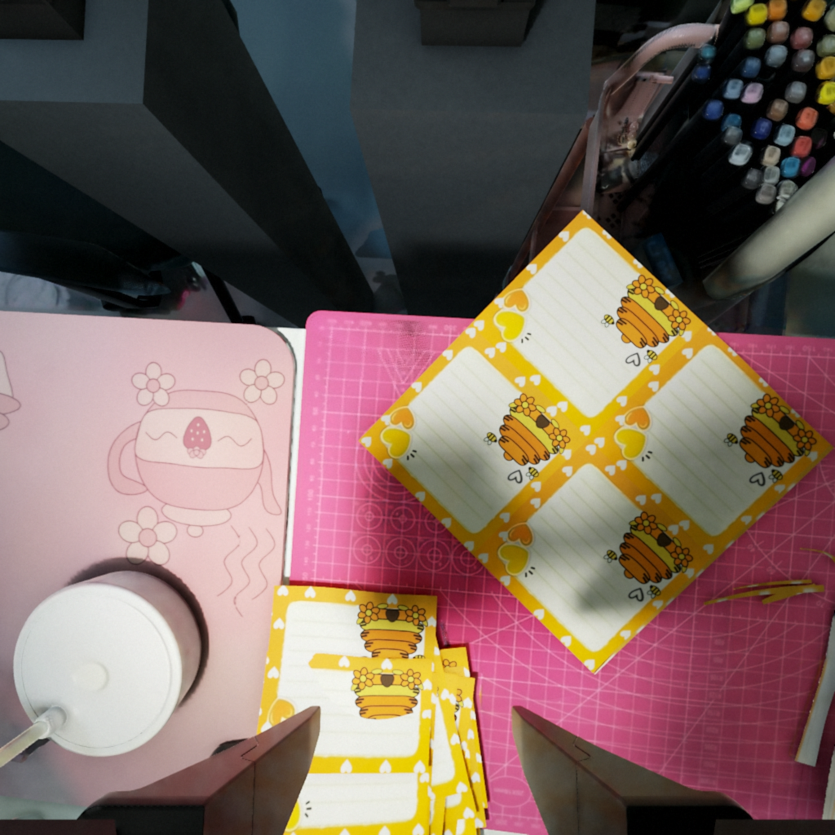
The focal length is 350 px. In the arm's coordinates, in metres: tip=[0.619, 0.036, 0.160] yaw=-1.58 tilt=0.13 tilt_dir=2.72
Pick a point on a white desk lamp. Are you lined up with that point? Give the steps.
White desk lamp: at (92, 696)
Where the gripper would land: (422, 623)
Error right in the picture ≈ -0.182 m
Error up in the picture ≈ -0.035 m
Picture right, in the arm's axes = (cos(yaw), sin(yaw)) = (cos(-1.58), sin(-1.58)) = (-0.009, -1.000)
Picture up, in the arm's axes = (-sin(yaw), cos(yaw)) = (1.000, -0.009)
Move = error right · picture right + error up · picture up = -0.182 · (-0.009, -1.000) + (-0.035) · (1.000, -0.009) = (-0.033, 0.182) m
Target = tip + move = (0.619, 0.036) + (-0.033, 0.182) = (0.586, 0.218) m
Distance to move = √((-0.033)² + 0.182²) = 0.185 m
Lined up (within 0.02 m)? 0.185 ≥ 0.02, so no
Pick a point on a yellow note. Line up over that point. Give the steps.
Yellow note: at (340, 743)
Where the gripper would land: (422, 623)
Error right in the picture ≈ -0.045 m
Error up in the picture ≈ -0.061 m
Picture right, in the arm's axes = (cos(yaw), sin(yaw)) = (cos(-1.58), sin(-1.58)) = (-0.009, -1.000)
Picture up, in the arm's axes = (-sin(yaw), cos(yaw)) = (1.000, -0.009)
Move = error right · picture right + error up · picture up = -0.045 · (-0.009, -1.000) + (-0.061) · (1.000, -0.009) = (-0.061, 0.046) m
Target = tip + move = (0.619, 0.036) + (-0.061, 0.046) = (0.558, 0.082) m
Distance to move = √((-0.061)² + 0.046²) = 0.076 m
Lined up to begin with (within 0.02 m)? 0.076 ≥ 0.02, so no
